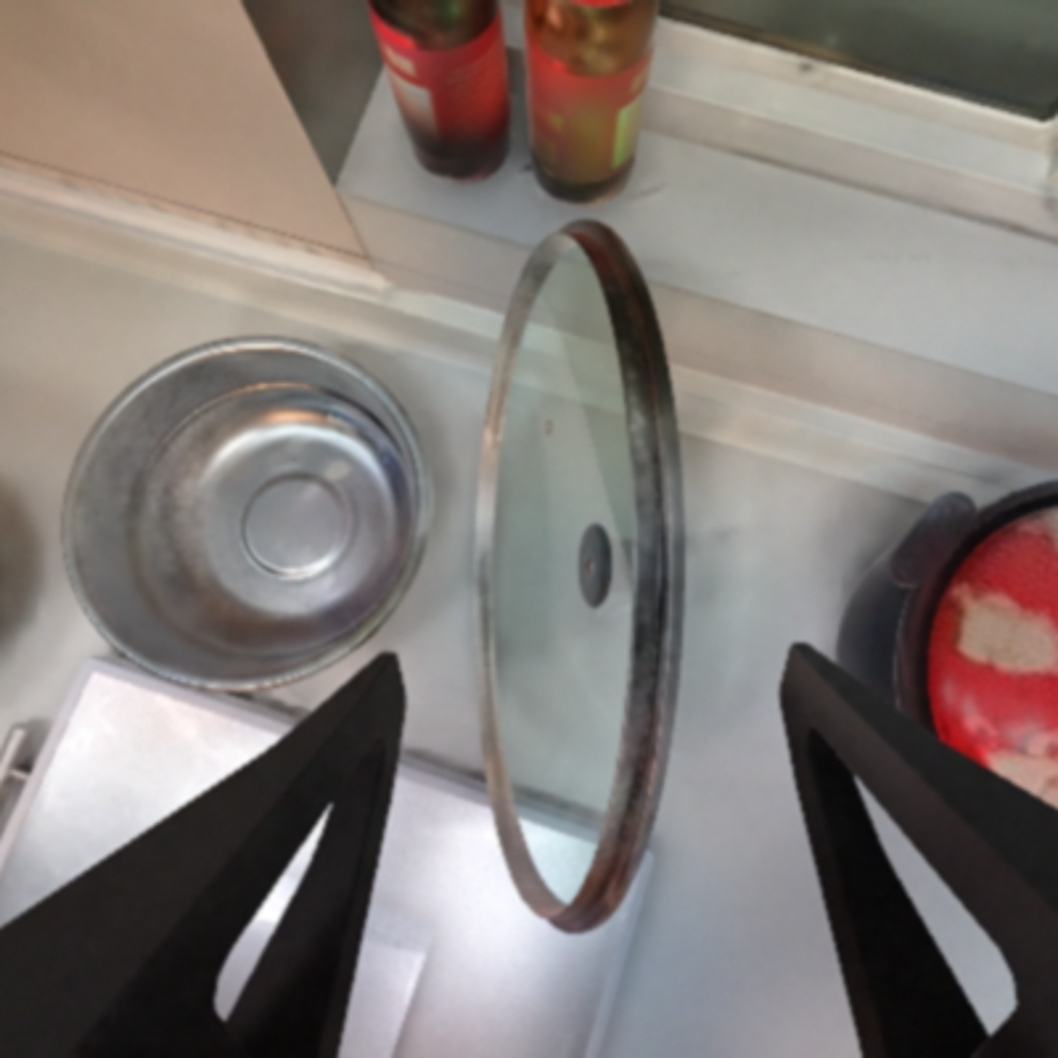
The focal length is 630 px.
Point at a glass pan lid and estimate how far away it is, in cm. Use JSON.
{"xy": [572, 347], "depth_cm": 32.7}
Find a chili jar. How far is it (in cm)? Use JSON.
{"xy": [577, 70], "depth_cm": 27.4}
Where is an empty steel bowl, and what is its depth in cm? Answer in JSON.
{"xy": [181, 562], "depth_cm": 45.6}
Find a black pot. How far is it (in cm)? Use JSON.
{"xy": [879, 659], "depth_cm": 38.1}
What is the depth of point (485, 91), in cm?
30.9
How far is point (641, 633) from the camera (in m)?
0.171
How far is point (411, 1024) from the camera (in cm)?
39.8
